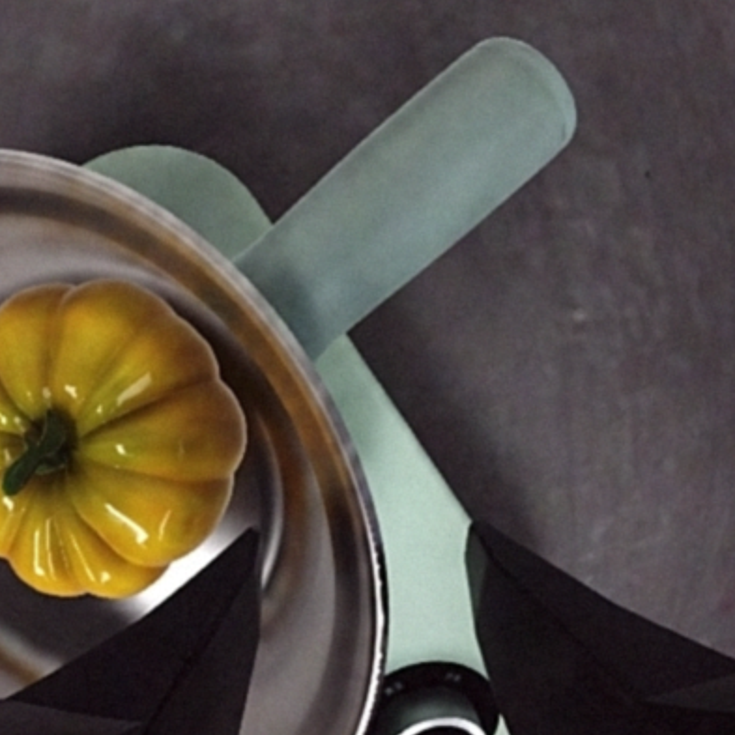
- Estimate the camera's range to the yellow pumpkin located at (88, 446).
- 0.117 m
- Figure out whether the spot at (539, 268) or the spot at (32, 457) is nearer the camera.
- the spot at (32, 457)
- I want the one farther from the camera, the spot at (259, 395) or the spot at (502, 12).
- the spot at (502, 12)
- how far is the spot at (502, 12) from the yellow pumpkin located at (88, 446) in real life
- 0.255 m
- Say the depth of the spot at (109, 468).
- 0.117 m
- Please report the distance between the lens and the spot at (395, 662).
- 0.174 m
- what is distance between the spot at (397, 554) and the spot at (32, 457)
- 0.111 m
